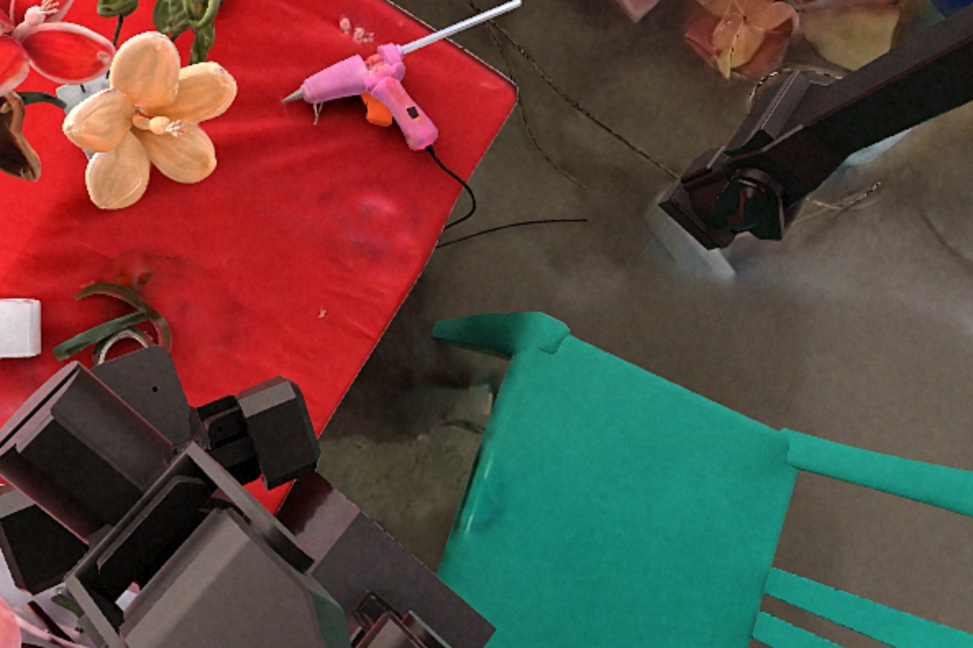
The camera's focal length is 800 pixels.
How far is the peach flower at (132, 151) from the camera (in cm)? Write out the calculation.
Real size ≈ 12.0 cm
Endpoints: (93, 202), (202, 62)
Size in pixels = √((202 − 93)² + (202 − 62)²) = 177 px
Distance = focal length × real size ÷ size in pixels = 800 × 12.0 ÷ 177 = 54.2 cm
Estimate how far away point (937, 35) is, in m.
0.43
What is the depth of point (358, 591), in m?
0.60
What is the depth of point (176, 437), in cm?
43.6
